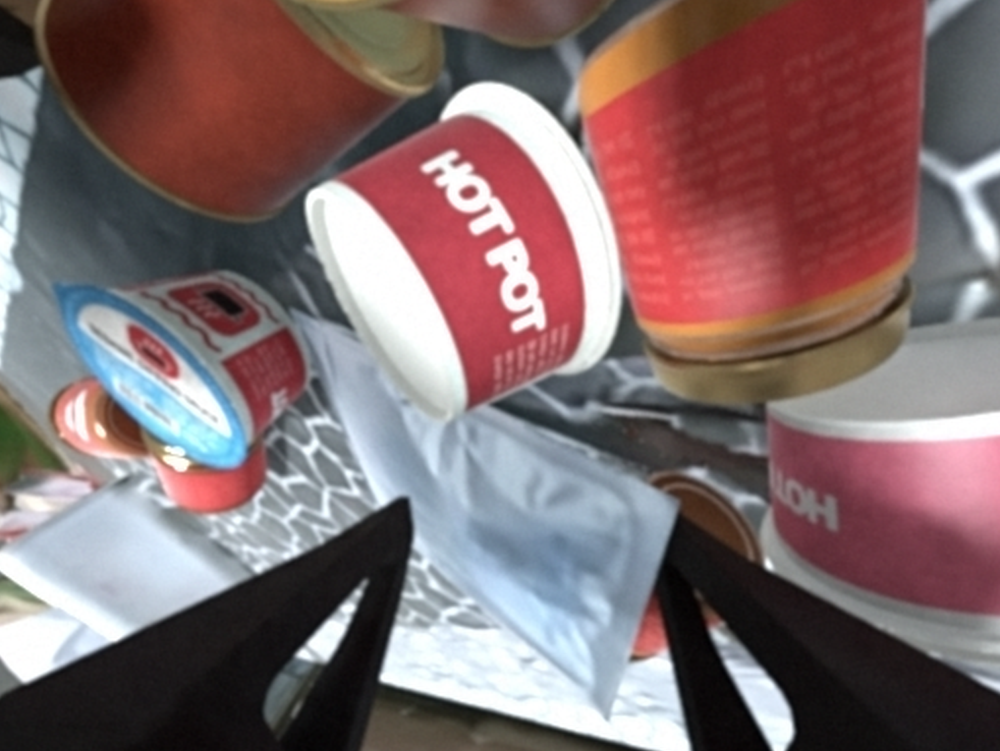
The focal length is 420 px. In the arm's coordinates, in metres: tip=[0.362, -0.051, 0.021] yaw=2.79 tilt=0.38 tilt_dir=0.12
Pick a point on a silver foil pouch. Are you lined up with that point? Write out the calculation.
Silver foil pouch: at (474, 474)
Spot straight below the gripper: (536, 504)
Offset right in the picture ≈ -0.023 m
Offset up in the picture ≈ -0.001 m
Picture right, in the arm's axes = (cos(yaw), sin(yaw)) = (cos(2.79), sin(2.79)) = (-0.939, 0.344)
Picture up, in the arm's axes = (-sin(yaw), cos(yaw)) = (-0.344, -0.939)
Move = offset right × picture right + offset up × picture up = -0.023 × (-0.939, 0.344) + (-0.001) × (-0.344, -0.939) = (0.022, -0.007) m
New position = tip + move = (0.362, -0.051) + (0.022, -0.007) = (0.384, -0.058) m
Distance to move = √(0.022² + (-0.007)²) = 0.023 m
Lined up (within 0.02 m)? 0.023 ≥ 0.02, so no
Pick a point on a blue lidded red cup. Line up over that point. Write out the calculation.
Blue lidded red cup: at (191, 362)
Spot straight below the gripper: (536, 504)
Offset right in the picture ≈ -0.127 m
Offset up in the picture ≈ 0.018 m
Picture right, in the arm's axes = (cos(yaw), sin(yaw)) = (cos(2.79), sin(2.79)) = (-0.939, 0.344)
Picture up, in the arm's axes = (-sin(yaw), cos(yaw)) = (-0.344, -0.939)
Move = offset right × picture right + offset up × picture up = -0.127 × (-0.939, 0.344) + 0.018 × (-0.344, -0.939) = (0.113, -0.061) m
New position = tip + move = (0.362, -0.051) + (0.113, -0.061) = (0.475, -0.112) m
Distance to move = √(0.113² + (-0.061)²) = 0.128 m
Lined up before moving (within 0.02 m)? 0.128 ≥ 0.02, so no
